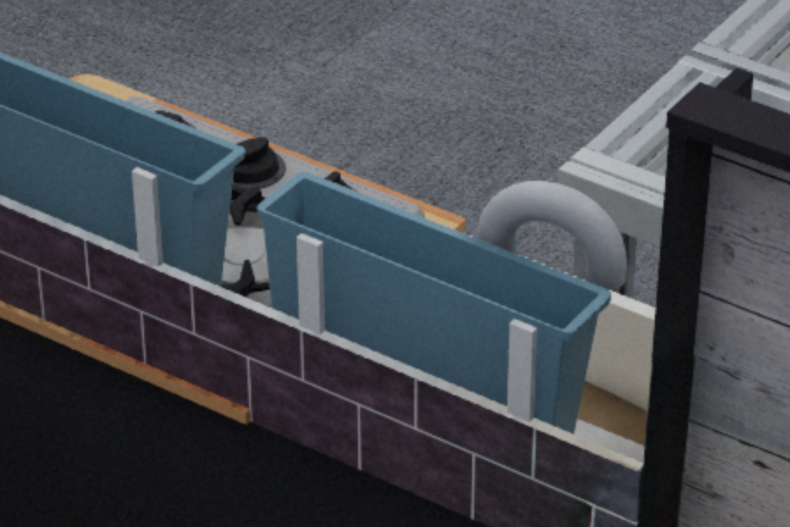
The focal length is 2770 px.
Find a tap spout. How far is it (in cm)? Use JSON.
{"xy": [494, 222], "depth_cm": 185.2}
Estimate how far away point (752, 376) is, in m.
1.77
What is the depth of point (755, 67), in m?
2.39
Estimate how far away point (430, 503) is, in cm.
195.5
